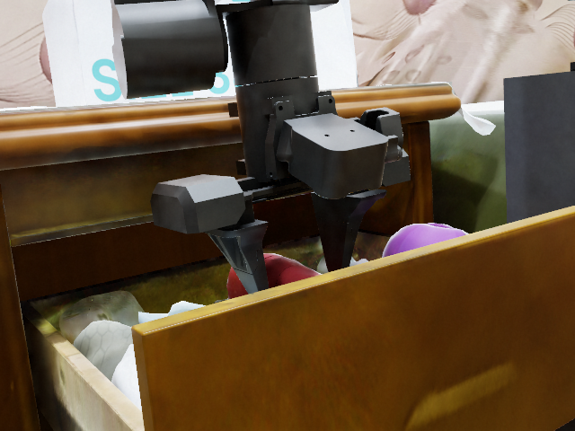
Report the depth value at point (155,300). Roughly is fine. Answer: 58 centimetres.
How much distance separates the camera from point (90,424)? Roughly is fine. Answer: 36 centimetres.
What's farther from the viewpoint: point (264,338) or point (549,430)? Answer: Point (549,430).
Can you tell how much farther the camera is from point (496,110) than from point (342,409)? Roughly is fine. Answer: 39 centimetres.
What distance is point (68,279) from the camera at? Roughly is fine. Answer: 79 centimetres.
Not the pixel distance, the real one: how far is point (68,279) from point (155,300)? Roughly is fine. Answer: 26 centimetres.
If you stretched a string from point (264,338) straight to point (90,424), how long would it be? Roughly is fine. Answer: 15 centimetres.
